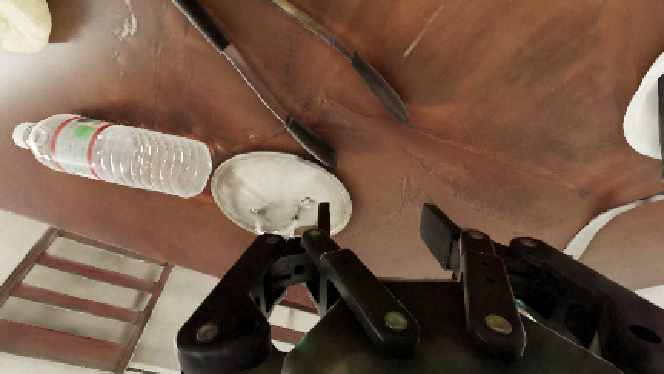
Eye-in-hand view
- Depth-wise, which is further back, the chair at pixel [76, 354] or the plastic water bottle at pixel [109, 156]?
- the chair
- Depth check: which is nearer the camera, point [412, 31] or point [606, 320]?
- point [606, 320]
- Of point [283, 177] and the white bowl at pixel [637, 117], which is a longer way from the camera?
- point [283, 177]
- What is the Euclidean distance between point [412, 31] and the plastic water bottle at pixel [109, 156]?
- about 297 millimeters
